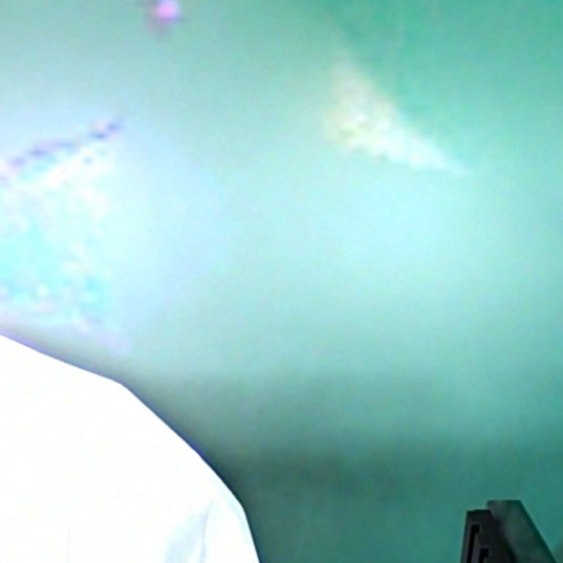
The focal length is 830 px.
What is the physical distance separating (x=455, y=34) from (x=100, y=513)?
115mm

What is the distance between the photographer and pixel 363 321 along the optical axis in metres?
0.170

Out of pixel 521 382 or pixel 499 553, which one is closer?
pixel 499 553

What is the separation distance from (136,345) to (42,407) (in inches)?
0.91

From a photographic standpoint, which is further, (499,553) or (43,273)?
(43,273)

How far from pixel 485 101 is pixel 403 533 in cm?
9.1

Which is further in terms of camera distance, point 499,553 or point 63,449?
point 63,449

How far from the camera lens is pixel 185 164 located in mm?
163

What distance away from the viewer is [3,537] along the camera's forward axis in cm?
14.6

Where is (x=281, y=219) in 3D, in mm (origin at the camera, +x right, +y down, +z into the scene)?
(0, -12, 166)

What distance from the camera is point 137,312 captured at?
166 mm

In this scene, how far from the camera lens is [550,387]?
6.94 inches

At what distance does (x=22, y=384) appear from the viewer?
155mm

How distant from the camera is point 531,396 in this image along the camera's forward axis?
0.578ft

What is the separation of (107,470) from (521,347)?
0.288ft

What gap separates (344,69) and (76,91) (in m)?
0.053

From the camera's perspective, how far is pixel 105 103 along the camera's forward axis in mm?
160

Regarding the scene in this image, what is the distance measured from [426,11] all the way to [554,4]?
0.026m

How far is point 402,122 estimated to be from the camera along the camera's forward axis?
0.166 m

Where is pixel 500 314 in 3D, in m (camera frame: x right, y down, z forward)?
(0.045, 0.007, 0.173)

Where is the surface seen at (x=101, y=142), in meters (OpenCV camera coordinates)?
(-0.035, -0.027, 0.160)
